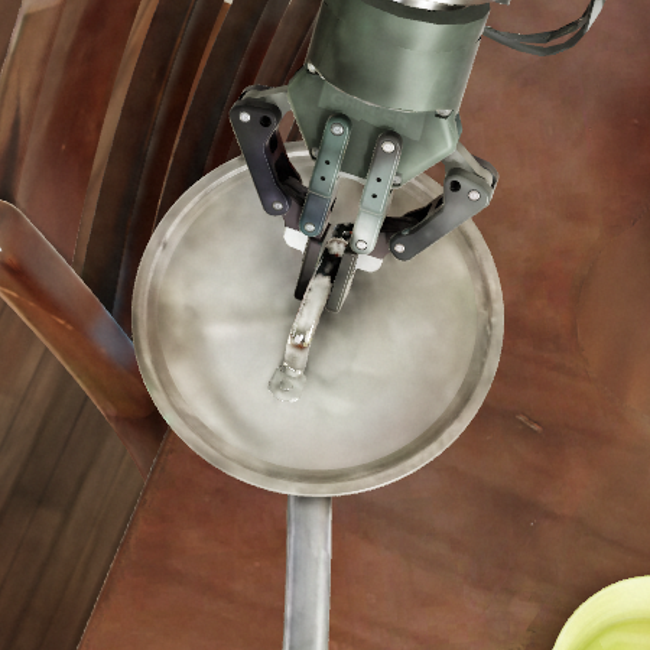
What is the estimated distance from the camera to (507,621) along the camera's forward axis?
998mm

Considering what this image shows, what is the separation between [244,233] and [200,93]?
0.187 meters

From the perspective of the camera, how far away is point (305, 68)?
2.805ft

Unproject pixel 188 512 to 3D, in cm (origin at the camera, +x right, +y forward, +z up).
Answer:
(-7.5, 101.0, -10.2)

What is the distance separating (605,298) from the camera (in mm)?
1054

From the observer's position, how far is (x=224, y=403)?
0.938 m

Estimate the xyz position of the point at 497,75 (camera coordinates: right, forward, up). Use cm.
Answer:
(10.3, 109.3, 14.8)

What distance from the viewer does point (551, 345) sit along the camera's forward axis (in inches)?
41.11

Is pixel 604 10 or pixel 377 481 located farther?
pixel 604 10

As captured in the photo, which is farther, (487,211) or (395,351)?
(487,211)

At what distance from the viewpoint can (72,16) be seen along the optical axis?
0.899 m

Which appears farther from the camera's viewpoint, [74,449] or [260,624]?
[74,449]

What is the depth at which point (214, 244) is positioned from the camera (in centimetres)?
96.3

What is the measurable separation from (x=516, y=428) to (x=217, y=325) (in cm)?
19.0

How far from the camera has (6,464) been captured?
5.847ft

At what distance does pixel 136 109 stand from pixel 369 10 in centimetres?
24.5

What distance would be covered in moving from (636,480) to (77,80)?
0.378 m
